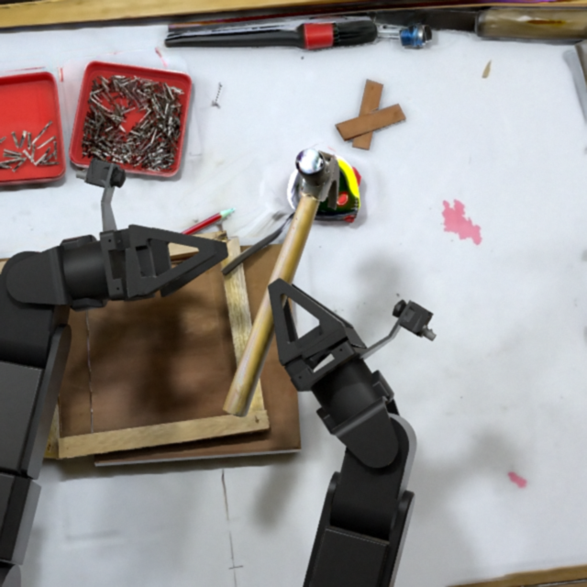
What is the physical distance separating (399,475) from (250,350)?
0.599 ft

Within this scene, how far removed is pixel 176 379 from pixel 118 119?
291mm

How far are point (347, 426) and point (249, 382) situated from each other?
10.7 cm

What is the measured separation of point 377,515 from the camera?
5.031 feet

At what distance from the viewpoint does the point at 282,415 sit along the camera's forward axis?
1.718m

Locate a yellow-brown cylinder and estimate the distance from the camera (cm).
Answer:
[544, 28], 182.0 cm

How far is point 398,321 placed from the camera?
155.4 cm

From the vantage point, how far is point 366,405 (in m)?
1.543

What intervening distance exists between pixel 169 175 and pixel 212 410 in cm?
25.8

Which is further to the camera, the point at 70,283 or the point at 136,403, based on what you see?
the point at 136,403

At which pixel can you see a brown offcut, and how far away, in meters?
(383,118), 1.813 meters

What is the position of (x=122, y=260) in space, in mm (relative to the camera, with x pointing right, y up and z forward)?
(-163, 32, 1600)

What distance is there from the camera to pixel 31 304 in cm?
158.6

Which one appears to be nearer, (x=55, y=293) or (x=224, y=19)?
(x=55, y=293)

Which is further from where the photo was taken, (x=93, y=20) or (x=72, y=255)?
(x=93, y=20)

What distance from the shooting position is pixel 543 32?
71.78 inches

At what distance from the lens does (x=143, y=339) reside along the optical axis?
5.670 ft

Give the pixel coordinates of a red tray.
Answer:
(22, 107)

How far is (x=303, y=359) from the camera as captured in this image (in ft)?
5.083

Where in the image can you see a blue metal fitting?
(411,35)

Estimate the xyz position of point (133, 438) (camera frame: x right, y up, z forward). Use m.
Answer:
(-0.161, -0.146, 1.691)
